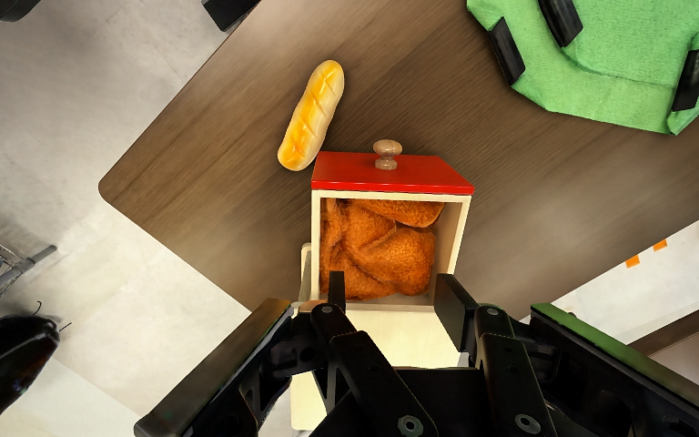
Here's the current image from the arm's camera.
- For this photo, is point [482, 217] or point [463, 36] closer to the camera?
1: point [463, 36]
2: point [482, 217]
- 1
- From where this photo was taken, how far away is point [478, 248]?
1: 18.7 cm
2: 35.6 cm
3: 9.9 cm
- 2
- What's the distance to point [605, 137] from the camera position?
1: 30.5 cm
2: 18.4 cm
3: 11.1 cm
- 1
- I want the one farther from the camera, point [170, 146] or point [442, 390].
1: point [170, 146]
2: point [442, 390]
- 1
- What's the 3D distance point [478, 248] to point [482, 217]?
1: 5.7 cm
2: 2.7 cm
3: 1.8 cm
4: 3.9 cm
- 4
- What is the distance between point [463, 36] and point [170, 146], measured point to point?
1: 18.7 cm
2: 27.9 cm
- 2
